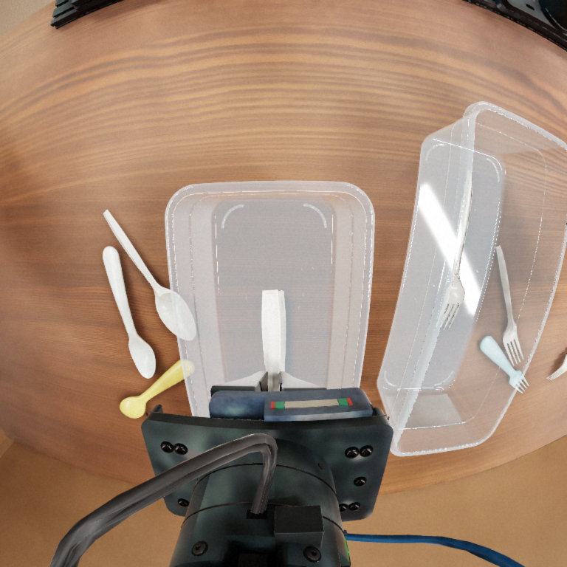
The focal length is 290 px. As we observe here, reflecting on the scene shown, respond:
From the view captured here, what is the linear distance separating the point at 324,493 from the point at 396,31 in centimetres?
36.8

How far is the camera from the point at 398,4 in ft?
0.636

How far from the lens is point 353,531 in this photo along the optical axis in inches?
13.38

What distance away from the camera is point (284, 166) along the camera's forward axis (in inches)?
10.03

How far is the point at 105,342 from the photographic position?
31.4 centimetres

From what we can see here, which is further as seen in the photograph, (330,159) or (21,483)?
(21,483)

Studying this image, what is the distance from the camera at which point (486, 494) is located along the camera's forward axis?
346 millimetres

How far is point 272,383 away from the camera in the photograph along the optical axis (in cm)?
19.7

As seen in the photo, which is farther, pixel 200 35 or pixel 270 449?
pixel 200 35

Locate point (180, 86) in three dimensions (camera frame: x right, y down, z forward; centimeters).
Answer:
(-10.1, -19.3, 22.9)

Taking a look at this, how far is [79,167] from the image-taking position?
0.251 meters

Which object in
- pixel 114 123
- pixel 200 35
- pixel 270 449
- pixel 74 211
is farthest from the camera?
pixel 74 211

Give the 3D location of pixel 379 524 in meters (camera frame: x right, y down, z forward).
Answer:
(0.157, 0.393, 0.345)

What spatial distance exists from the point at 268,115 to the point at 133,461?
53.5 cm

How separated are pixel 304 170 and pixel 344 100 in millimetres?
80

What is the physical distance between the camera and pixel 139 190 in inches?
10.27

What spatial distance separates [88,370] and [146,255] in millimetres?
202

